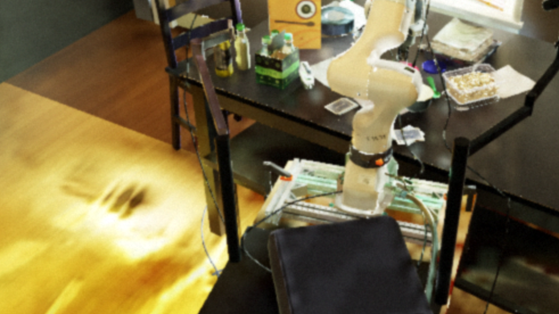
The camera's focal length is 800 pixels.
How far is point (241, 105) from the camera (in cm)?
280.5
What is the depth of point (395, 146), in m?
2.520
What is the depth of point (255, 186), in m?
2.893
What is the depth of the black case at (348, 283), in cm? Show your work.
Real size: about 35.2 cm
Opposite edges: (276, 296), (416, 272)
Size in pixels = sqrt((416 - 276)^2 + (296 - 272)^2) = 142 px
Distance from the camera = focal length * real size / size in pixels = 800 * 35.2 / 142 = 198.3 cm
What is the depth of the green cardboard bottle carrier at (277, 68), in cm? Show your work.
Real size: about 18.3 cm
Opposite edges: (277, 34), (277, 88)
Size in pixels = 88 - 34 = 54 px
Distance from the camera = focal length * real size / size in pixels = 800 * 18.3 / 54 = 271.1 cm
